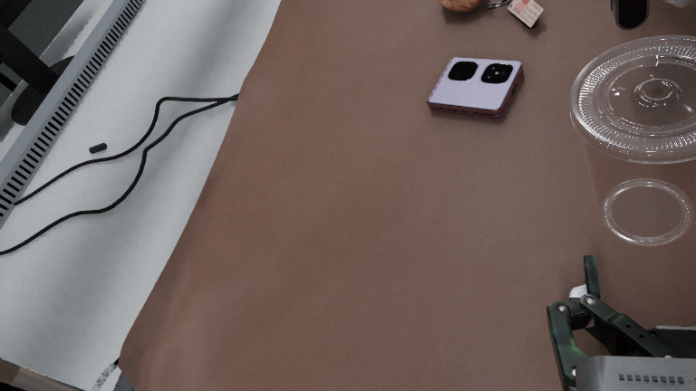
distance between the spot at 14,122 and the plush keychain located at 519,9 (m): 1.011
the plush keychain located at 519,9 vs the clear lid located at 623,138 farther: plush keychain
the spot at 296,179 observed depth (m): 0.601
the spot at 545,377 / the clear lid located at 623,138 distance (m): 0.187
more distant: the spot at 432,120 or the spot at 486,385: spot at 432,120
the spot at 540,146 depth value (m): 0.495
